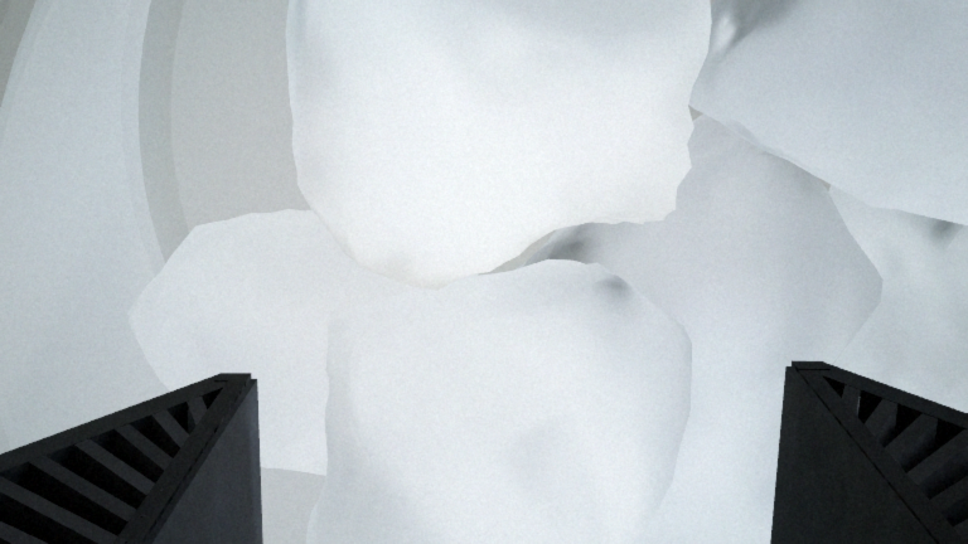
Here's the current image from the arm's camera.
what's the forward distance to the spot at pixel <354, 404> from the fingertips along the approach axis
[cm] Close to 1.5cm.
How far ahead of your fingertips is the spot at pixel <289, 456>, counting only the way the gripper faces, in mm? I'd say 31mm.
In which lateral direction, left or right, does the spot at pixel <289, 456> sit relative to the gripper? It's left for the spot at pixel <289, 456>.
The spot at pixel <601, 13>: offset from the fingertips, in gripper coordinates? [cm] Move 0.8cm to the right, 4.0cm up and 1.8cm forward.
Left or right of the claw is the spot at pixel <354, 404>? Going by the photo, left.
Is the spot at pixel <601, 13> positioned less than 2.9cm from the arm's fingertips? No
